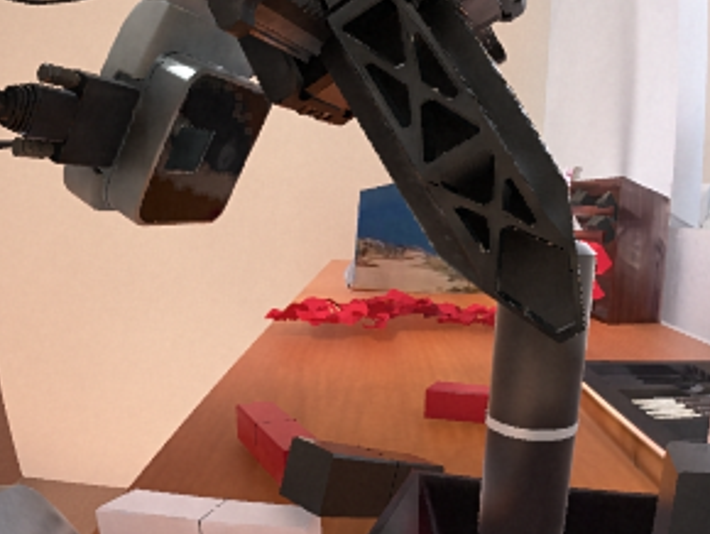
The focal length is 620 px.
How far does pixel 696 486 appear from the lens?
0.351ft

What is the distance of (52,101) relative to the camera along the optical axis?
0.390 feet

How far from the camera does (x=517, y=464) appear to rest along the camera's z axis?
124 millimetres

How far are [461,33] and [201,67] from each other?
0.062 metres

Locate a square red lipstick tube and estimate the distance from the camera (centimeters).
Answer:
(476,402), 36.8 centimeters

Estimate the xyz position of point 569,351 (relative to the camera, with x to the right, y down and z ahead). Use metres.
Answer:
(0.044, 0.018, 0.121)

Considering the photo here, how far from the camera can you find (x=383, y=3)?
4.45 inches

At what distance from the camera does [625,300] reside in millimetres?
725

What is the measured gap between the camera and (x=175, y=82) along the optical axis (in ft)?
0.451

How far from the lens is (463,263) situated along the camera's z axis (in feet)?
0.380

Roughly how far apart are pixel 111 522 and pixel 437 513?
0.124 m

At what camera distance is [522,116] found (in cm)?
11.1

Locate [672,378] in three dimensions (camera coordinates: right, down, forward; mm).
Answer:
(242, 85, 423)

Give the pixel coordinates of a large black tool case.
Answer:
(659, 378)

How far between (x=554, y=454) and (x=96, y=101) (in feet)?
0.422

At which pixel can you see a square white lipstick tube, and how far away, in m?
(155, 527), 0.208 m

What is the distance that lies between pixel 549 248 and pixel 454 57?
4.2cm
